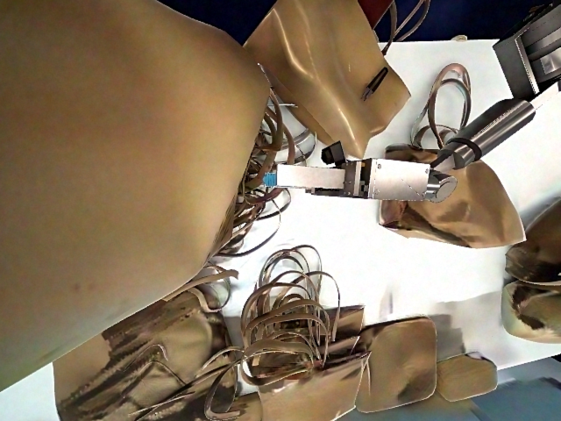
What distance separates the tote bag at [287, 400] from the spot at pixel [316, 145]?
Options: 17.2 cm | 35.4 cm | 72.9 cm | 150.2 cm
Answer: 72.9 cm
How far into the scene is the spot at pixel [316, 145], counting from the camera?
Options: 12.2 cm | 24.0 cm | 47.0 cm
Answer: 47.0 cm
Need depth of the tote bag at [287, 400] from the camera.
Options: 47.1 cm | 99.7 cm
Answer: 47.1 cm
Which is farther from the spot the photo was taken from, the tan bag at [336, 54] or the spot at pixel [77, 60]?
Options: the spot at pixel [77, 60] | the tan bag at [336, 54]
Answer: the tan bag at [336, 54]
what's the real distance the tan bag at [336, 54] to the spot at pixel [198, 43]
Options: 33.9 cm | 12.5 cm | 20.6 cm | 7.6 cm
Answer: 33.9 cm
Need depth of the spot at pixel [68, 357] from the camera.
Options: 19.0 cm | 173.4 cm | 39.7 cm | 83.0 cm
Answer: 39.7 cm
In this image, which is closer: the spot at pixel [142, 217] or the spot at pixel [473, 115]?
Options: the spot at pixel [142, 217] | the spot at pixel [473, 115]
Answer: the spot at pixel [142, 217]
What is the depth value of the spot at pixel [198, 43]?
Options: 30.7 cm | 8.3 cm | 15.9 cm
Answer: 15.9 cm
